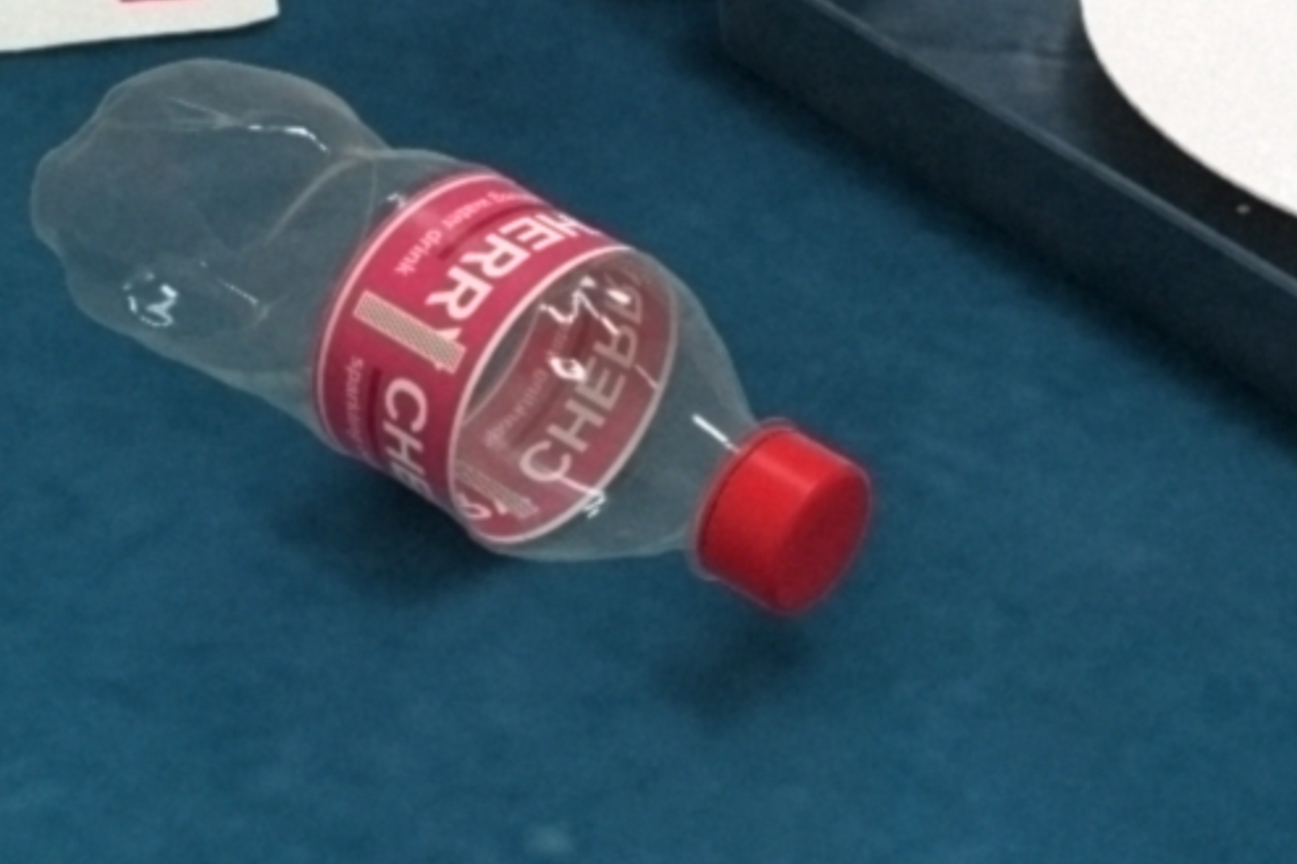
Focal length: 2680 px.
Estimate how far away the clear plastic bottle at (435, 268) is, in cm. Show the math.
True size ≈ 5.9 cm
Edge pixels: (336, 449), (490, 169)
Apparent size = sqrt((490 - 336)^2 + (449 - 169)^2) = 320 px
Distance from the camera = focal length * true size / apparent size = 2680 * 5.9 / 320 = 49.4 cm
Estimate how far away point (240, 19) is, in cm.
64.7
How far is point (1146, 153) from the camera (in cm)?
63.6
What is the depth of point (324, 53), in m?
0.644
